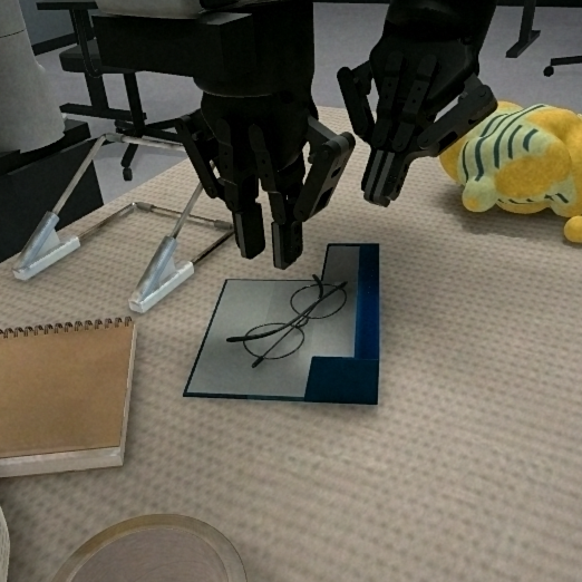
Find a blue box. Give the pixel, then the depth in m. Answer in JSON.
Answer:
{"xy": [339, 355], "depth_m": 0.466}

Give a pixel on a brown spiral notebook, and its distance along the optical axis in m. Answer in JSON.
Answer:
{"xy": [29, 399], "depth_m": 0.426}

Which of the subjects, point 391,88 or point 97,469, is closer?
point 97,469

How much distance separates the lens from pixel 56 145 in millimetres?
900

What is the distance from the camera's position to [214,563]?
0.280 metres

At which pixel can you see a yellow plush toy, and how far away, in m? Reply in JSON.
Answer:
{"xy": [576, 156], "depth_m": 0.587}

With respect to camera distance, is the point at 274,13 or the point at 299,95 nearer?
the point at 274,13

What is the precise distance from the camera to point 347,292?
0.538m

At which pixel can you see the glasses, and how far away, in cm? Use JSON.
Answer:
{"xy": [298, 327], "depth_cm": 49.4}

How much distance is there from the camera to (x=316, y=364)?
408mm

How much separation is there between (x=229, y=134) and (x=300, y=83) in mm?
58

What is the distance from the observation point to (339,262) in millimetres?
543

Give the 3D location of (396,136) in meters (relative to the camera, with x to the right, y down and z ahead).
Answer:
(0.078, -0.114, 0.473)

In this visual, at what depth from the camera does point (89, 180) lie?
0.953m

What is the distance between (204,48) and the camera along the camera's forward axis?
306 millimetres

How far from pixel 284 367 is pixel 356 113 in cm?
20.3

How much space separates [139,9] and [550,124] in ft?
1.380

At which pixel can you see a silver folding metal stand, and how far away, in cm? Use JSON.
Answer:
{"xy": [42, 239], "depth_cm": 60.2}

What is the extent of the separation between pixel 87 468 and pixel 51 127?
639mm

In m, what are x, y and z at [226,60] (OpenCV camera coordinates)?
(-0.031, -0.109, 0.305)

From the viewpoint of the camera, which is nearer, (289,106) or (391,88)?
(289,106)

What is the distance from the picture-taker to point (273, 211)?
42.1 cm
